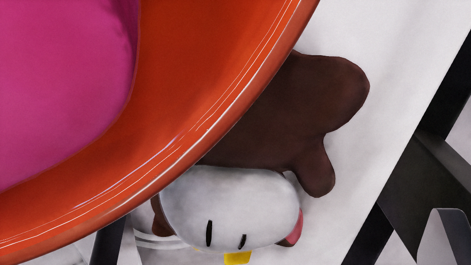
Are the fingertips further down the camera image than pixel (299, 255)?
No.
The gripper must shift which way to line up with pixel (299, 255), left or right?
Right, I think.
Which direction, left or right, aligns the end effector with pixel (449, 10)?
Pretty sure it's right.
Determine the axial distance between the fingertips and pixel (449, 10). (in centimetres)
5 cm from the fingertips.
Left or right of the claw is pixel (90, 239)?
For pixel (90, 239), it's left.
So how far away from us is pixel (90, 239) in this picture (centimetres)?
17 cm.
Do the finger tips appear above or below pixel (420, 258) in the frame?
In the frame, the finger tips are above pixel (420, 258).
